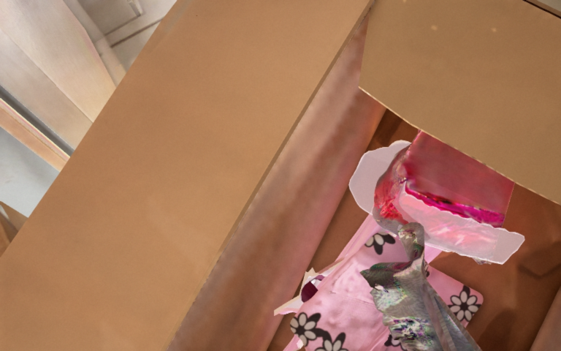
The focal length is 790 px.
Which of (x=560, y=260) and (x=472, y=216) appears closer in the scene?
(x=472, y=216)

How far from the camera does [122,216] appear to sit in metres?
0.54

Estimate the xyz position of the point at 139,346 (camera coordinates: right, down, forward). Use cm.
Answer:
(-9.1, 11.1, 51.1)

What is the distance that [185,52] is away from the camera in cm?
56.3

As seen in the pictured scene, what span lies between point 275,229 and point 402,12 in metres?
0.20

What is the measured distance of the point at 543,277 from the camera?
0.81m

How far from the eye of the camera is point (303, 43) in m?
0.56

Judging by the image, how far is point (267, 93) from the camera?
55.0 cm

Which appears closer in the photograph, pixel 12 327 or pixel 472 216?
pixel 12 327

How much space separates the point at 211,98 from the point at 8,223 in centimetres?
23.8

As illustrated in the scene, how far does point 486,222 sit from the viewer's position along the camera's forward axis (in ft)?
2.45

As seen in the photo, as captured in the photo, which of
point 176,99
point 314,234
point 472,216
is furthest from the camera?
point 314,234

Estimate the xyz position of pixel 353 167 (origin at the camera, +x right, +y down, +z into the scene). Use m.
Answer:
(0.079, -0.008, 0.851)

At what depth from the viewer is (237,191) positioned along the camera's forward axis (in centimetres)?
53.3

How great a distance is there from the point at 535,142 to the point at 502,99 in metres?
0.04

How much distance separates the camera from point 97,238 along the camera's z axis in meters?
0.54

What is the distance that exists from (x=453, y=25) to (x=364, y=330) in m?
0.31
